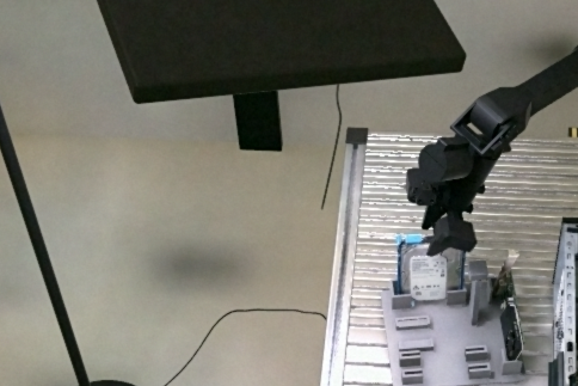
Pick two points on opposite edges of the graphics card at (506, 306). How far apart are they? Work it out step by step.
True size ~ 16.8 cm
Edge pixels: (504, 261), (510, 360)
Size in the image = sqrt((510 - 504)**2 + (360 - 261)**2) = 99 px
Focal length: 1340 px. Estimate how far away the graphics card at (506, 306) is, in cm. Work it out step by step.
Depth = focal length * true size / size in the image = 1340 * 16.8 / 99 = 227.4 cm
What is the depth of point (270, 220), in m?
3.469
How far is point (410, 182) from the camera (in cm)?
205.6
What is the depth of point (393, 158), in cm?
248.4
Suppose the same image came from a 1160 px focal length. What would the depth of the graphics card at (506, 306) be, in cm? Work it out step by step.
Depth = focal length * true size / size in the image = 1160 * 16.8 / 99 = 196.8 cm
